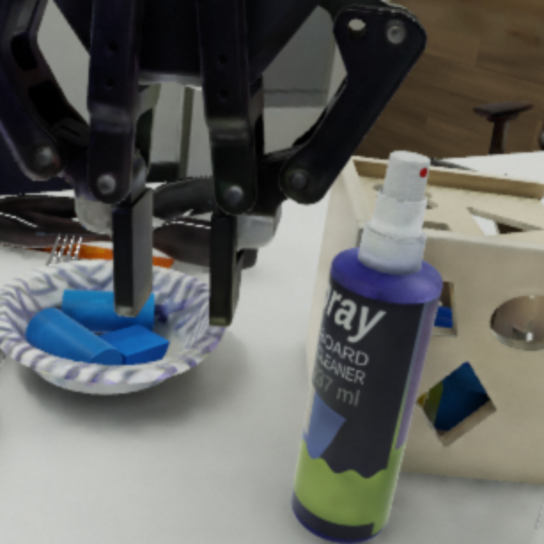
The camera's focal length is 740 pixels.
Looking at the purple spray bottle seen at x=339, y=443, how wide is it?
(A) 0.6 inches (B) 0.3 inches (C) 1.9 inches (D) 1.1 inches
C
